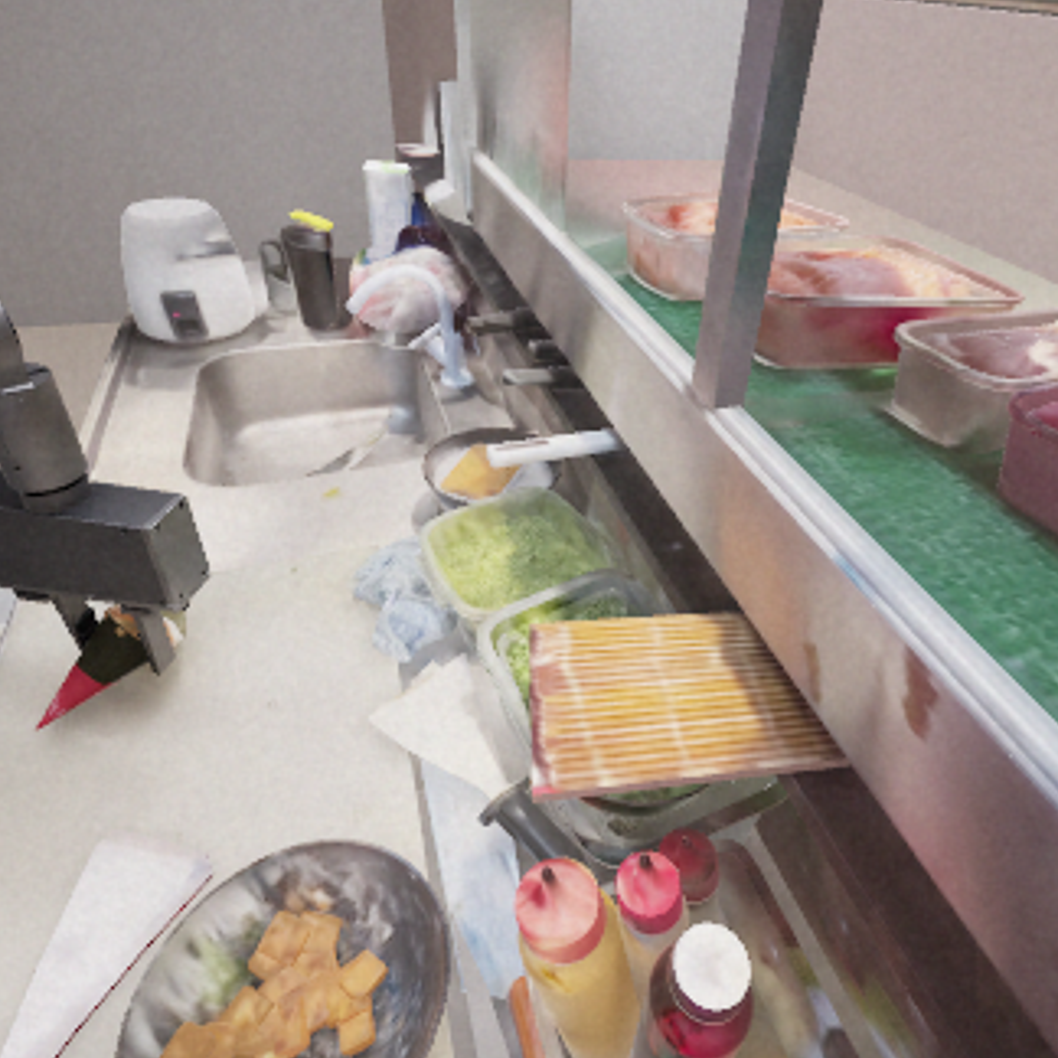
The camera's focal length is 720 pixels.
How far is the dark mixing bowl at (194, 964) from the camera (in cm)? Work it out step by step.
Actual size: about 17.3 cm
Opposite edges: (141, 976), (449, 976)
Size in pixels = 449 - 141 = 308 px
Depth = focal length * actual size / size in pixels = 720 * 17.3 / 308 = 40.4 cm
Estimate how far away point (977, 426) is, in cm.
44.7
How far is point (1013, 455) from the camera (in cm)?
40.7
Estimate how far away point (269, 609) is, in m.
0.728
